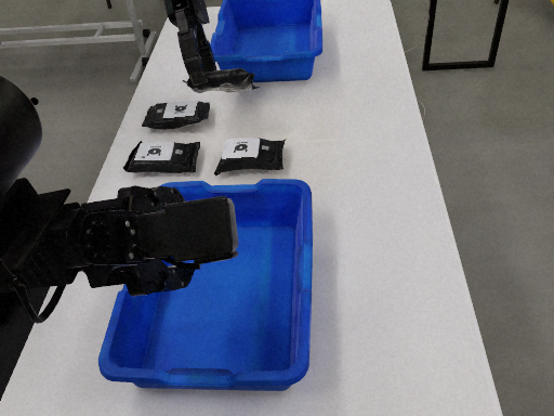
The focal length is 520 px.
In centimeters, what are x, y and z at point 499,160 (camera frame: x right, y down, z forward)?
(86.0, -18.2, 200.9)

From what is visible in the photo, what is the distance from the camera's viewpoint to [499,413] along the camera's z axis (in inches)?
22.88

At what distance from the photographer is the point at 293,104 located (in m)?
1.05

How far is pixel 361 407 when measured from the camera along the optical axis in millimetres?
598

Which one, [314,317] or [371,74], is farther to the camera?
[371,74]

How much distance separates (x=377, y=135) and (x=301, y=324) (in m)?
0.48

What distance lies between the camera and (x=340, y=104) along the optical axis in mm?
1041

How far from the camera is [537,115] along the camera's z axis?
86.32 inches

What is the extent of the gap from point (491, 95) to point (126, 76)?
5.916 feet

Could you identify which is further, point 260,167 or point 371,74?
point 371,74

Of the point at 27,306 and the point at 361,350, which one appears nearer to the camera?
the point at 27,306

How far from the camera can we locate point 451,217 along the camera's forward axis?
1.82 m

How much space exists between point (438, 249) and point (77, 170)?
180.0cm

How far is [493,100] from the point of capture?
229.6cm

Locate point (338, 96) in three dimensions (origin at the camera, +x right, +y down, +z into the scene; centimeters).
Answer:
(12.5, -22.7, 106.1)

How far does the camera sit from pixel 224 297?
0.72m

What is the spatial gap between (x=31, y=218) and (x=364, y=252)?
1.666 ft
